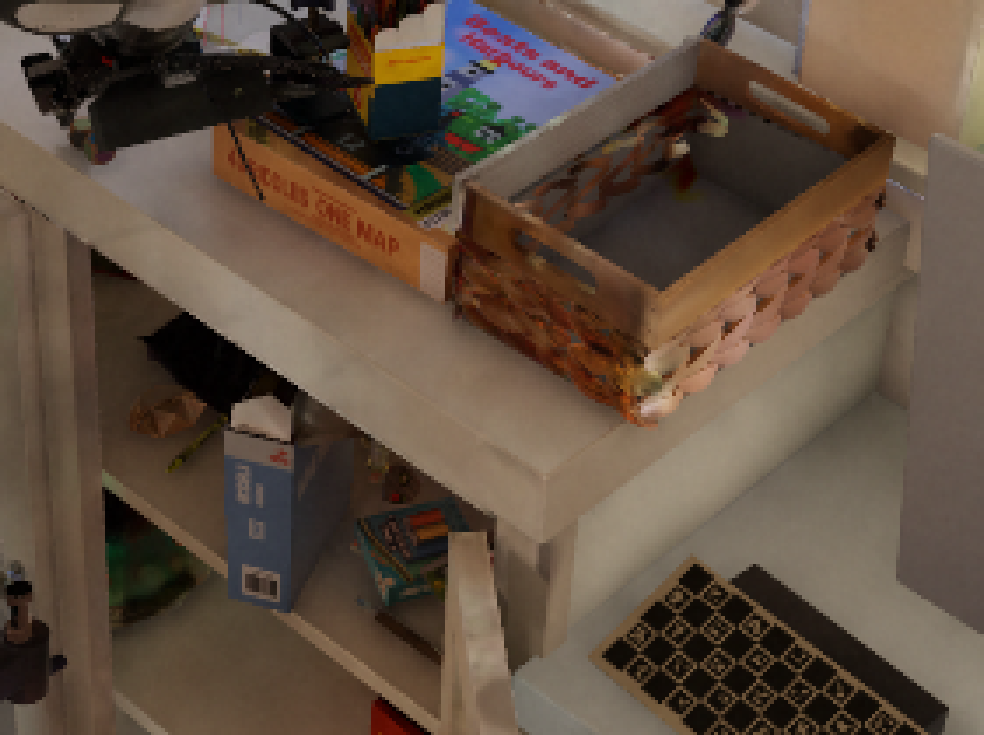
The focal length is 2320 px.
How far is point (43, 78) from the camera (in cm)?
172.7
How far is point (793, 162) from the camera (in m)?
1.838
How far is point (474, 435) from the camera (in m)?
1.633
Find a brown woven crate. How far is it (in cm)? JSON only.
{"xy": [705, 222], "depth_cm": 185.5}
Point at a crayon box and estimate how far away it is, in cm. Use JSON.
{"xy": [404, 54], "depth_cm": 177.9}
